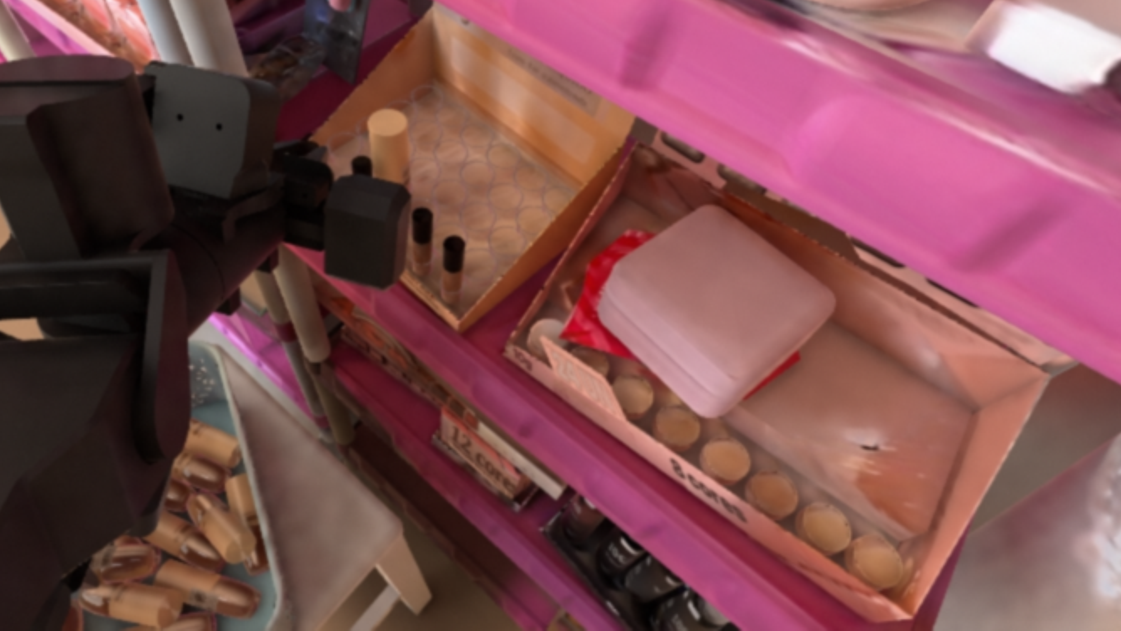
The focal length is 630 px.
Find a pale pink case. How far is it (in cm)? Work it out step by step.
Pixel: (672, 312)
Opposite edges: (649, 239), (776, 367)
Apparent size = sqrt((776 - 649)^2 + (367 - 239)^2) = 180 px
Real size ≈ 10.2 cm
Depth = focal length * real size / apparent size = 630 * 10.2 / 180 = 35.7 cm
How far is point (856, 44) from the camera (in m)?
0.159
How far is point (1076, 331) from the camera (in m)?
0.152
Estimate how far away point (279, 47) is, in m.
0.560
